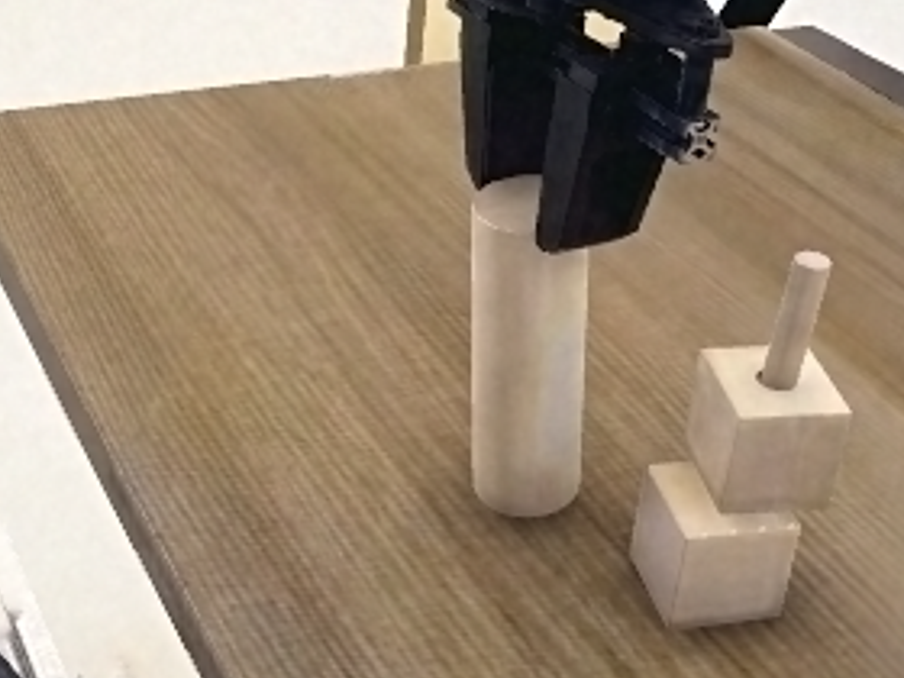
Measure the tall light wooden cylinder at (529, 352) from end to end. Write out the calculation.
Real span ≈ 9.3 cm
Edge pixels: (529, 175), (529, 516)
Span in pixels = 516 - 175 = 341 px
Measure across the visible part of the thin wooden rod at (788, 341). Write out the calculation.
Real span ≈ 3.7 cm
Edge pixels: (774, 390), (815, 251)
Span in pixels = sqrt((815 - 774)^2 + (390 - 251)^2) = 145 px
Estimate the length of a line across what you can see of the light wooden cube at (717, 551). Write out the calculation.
Real span ≈ 4.1 cm
Edge pixels: (633, 537), (790, 564)
Span in pixels = sqrt((790 - 633)^2 + (564 - 537)^2) = 159 px
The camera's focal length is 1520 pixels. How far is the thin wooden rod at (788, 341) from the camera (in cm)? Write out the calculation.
Distance from the camera = focal length * real span / span in pixels = 1520 * 3.7 / 145 = 38.8 cm
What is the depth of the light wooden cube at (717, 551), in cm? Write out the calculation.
Distance from the camera = focal length * real span / span in pixels = 1520 * 4.1 / 159 = 39.2 cm
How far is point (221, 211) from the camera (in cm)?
54.5
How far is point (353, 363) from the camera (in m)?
0.468
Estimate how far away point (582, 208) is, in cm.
36.0
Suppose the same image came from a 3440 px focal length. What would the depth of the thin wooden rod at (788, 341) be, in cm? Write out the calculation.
Distance from the camera = focal length * real span / span in pixels = 3440 * 3.7 / 145 = 87.8 cm
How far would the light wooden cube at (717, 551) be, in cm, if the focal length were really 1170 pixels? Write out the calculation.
Distance from the camera = focal length * real span / span in pixels = 1170 * 4.1 / 159 = 30.2 cm
